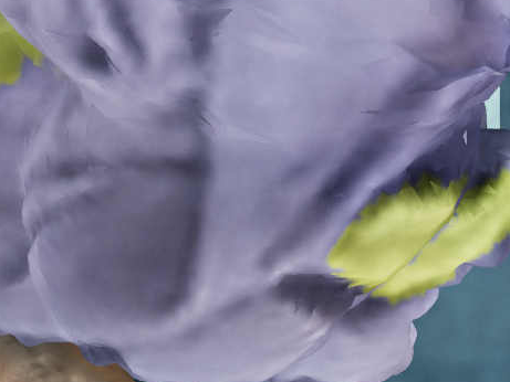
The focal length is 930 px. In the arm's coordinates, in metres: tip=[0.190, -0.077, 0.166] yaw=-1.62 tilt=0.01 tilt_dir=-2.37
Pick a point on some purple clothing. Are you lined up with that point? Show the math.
Purple clothing: at (303, 41)
Where the gripper would land: (151, 136)
Gap right in the image ≈ 0.026 m
Gap up in the image ≈ 0.019 m
Image right, in the arm's axes = (cos(yaw), sin(yaw)) = (cos(-1.62), sin(-1.62)) = (-0.049, -0.999)
Image up, in the arm's axes = (-sin(yaw), cos(yaw)) = (0.999, -0.049)
Move = gap right · image right + gap up · image up = 0.026 · (-0.049, -0.999) + 0.019 · (0.999, -0.049) = (0.018, -0.027) m
New position = tip + move = (0.190, -0.077) + (0.018, -0.027) = (0.208, -0.104) m
Distance to move = √(0.018² + (-0.027)²) = 0.032 m
Lined up (within 0.02 m)? 0.032 ≥ 0.02, so no
